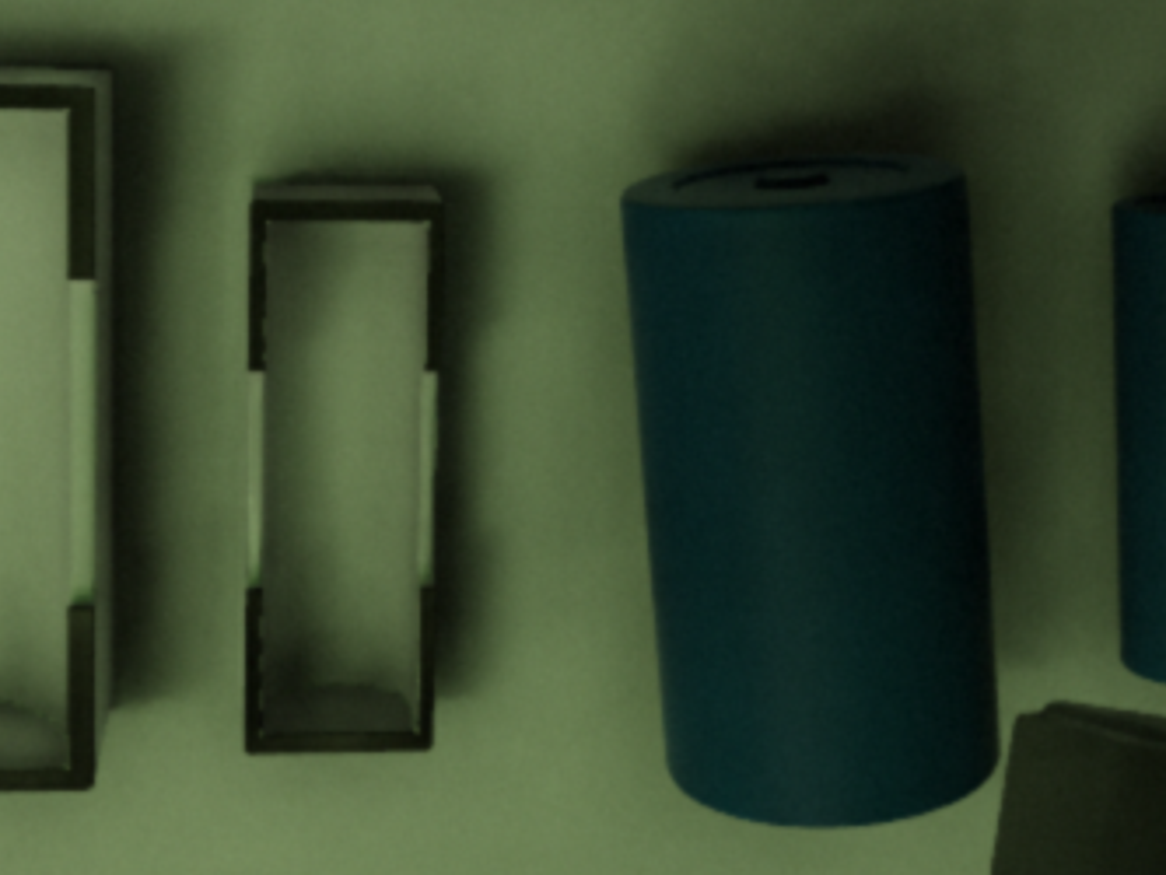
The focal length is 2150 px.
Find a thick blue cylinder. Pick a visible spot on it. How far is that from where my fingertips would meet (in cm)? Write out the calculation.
Where the fingertips would meet: pixel (490, 787), depth: about 9.8 cm
Thick blue cylinder: pixel (772, 439), depth: about 19.2 cm
Forward = object depth - fingertip depth = 19.2 - 9.8 = 9.4 cm
Right of the fingertips: about 2.2 cm
Down from the fingertips: about -0.5 cm
Total distance = sqrt(forward^2 + right^2 + down^2) = sqrt(9.4^2 + 2.2^2 + (-0.5)^2) = 9.7 cm
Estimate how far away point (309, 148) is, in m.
0.215
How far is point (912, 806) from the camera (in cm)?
19.7
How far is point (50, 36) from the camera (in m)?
0.210
